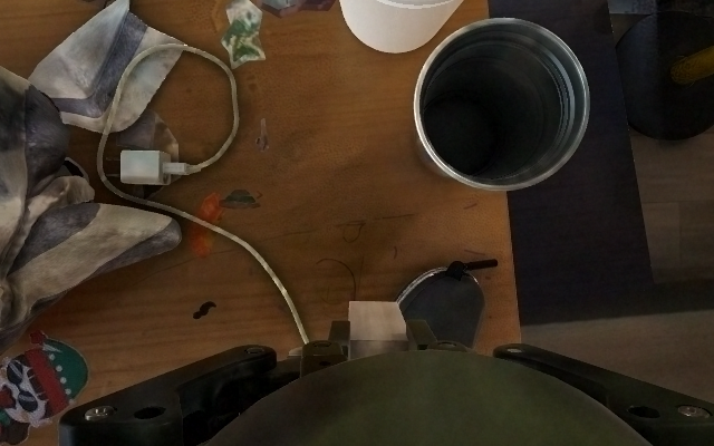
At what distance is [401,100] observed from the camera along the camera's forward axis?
0.404 meters

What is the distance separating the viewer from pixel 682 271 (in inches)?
53.35

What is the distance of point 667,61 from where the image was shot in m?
1.303

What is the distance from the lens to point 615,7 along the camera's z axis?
1323mm

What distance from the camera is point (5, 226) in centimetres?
29.2

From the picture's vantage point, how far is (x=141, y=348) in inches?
16.01

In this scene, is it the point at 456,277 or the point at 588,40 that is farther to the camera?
the point at 588,40

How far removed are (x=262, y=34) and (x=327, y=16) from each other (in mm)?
54

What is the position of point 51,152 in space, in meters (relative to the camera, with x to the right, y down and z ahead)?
(-0.203, -0.047, 0.334)

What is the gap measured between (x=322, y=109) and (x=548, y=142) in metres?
0.177

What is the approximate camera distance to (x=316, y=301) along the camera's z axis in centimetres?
40.7

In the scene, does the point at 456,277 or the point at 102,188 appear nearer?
the point at 456,277

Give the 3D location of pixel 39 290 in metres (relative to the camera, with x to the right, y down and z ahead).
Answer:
(-0.200, 0.043, 0.316)

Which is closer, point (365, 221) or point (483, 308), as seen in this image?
point (483, 308)

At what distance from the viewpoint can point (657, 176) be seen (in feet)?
4.417

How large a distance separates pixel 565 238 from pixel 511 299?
1.974 ft

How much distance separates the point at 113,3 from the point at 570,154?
0.351 m
